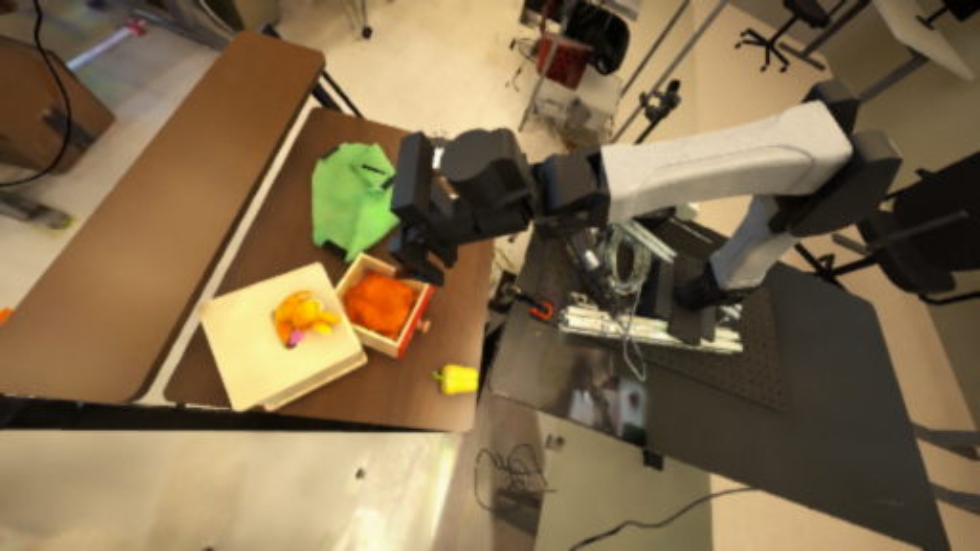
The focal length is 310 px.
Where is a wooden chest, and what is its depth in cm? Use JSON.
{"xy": [238, 314], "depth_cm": 39.5}
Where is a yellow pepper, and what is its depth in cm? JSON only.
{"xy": [458, 377], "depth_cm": 50.1}
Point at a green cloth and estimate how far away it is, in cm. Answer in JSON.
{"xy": [356, 190], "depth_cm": 62.6}
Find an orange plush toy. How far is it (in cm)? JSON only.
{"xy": [311, 307], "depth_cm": 39.3}
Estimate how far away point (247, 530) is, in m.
0.903
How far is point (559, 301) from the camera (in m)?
0.620
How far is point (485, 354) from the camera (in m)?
1.225
